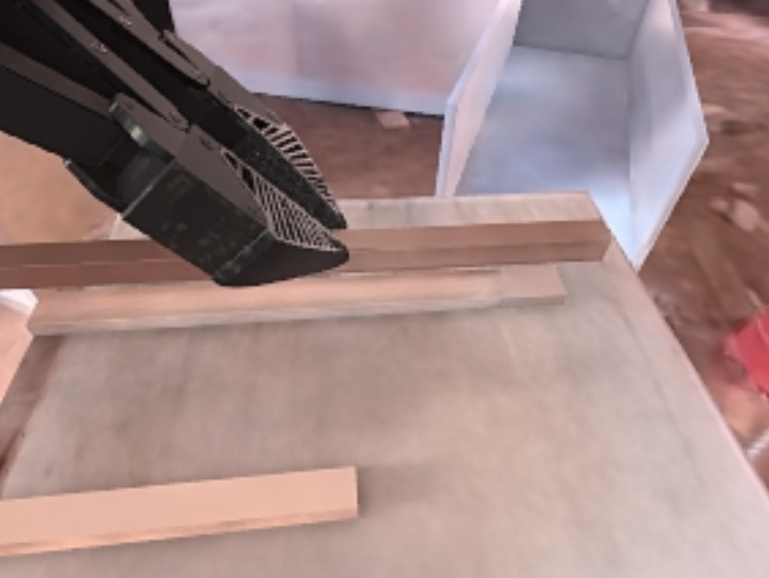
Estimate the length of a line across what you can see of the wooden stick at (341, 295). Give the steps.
Actual size ≈ 32.2 cm
Edge pixels: (30, 314), (561, 283)
Size in the image = √((561 − 30)² + (314 − 283)²) = 532 px
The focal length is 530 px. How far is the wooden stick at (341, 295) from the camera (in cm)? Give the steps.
Depth = focal length × actual size / size in the image = 530 × 32.2 / 532 = 32.1 cm
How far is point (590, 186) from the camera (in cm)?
112.2
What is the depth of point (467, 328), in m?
0.33
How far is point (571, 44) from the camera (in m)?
1.61
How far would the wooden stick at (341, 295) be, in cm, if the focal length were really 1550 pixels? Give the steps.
Depth = focal length × actual size / size in the image = 1550 × 32.2 / 532 = 93.8 cm
